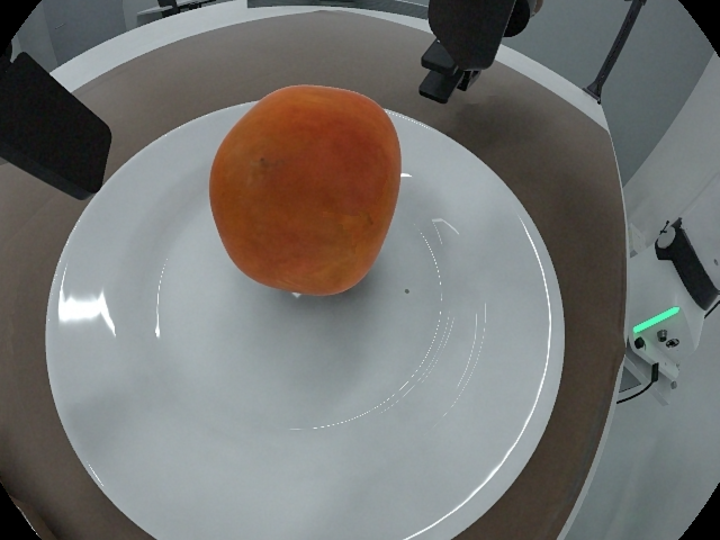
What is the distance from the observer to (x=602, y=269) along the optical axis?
0.540ft

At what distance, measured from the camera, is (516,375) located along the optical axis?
8.8 cm

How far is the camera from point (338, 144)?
0.210ft

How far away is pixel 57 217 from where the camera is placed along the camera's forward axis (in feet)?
0.410

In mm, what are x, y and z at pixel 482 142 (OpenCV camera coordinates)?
(109, -114, 224)

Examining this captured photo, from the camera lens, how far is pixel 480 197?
13.5cm

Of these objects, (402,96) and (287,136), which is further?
(402,96)

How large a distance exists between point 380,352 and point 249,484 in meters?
0.068

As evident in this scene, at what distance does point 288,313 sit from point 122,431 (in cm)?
8.0

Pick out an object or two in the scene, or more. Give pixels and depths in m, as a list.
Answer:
- orange fruit (326, 154): 0.063 m

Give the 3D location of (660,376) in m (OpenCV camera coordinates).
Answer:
(0.476, 0.168, 0.251)

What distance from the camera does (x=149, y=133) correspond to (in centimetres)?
18.0

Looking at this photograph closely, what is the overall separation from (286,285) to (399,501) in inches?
3.00

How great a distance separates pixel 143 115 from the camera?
0.647 feet

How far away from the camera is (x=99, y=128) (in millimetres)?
45

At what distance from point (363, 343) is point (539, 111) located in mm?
429

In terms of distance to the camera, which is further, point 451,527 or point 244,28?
point 244,28

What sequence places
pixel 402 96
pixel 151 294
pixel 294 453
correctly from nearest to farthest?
pixel 294 453, pixel 151 294, pixel 402 96
